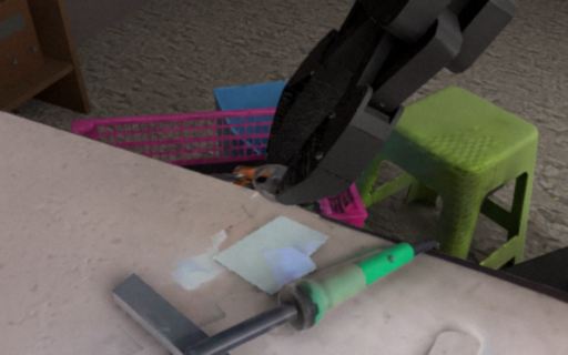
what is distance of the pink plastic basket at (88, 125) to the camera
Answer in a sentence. In camera coordinates, the pink plastic basket at (88, 125) has a depth of 87.2 centimetres.
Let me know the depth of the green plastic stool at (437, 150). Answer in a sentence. Relative to the camera, the green plastic stool at (437, 150) sits at a depth of 110.6 centimetres.
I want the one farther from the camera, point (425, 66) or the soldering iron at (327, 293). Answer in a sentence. Depth comparison of point (425, 66) and the soldering iron at (327, 293): the farther is the soldering iron at (327, 293).
